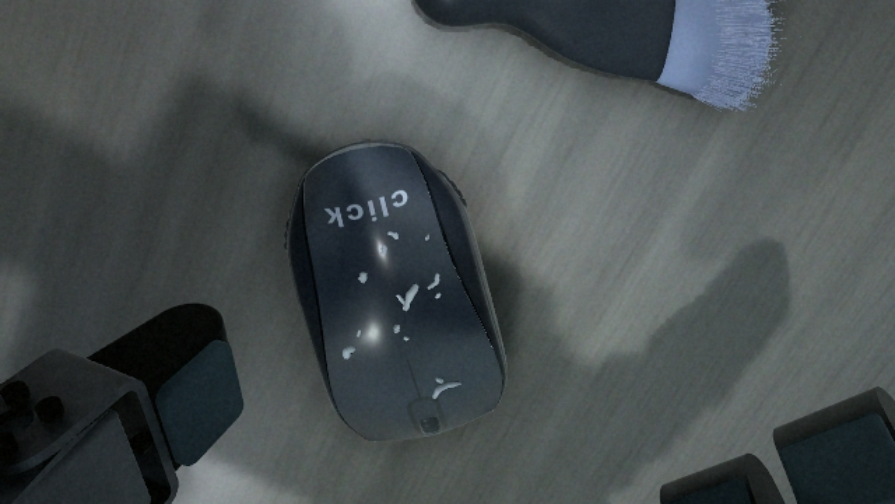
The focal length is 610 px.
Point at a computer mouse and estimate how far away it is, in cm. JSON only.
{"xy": [389, 349], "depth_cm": 16.7}
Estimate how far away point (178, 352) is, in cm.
12.1
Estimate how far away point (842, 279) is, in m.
0.215
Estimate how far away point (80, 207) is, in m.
0.179
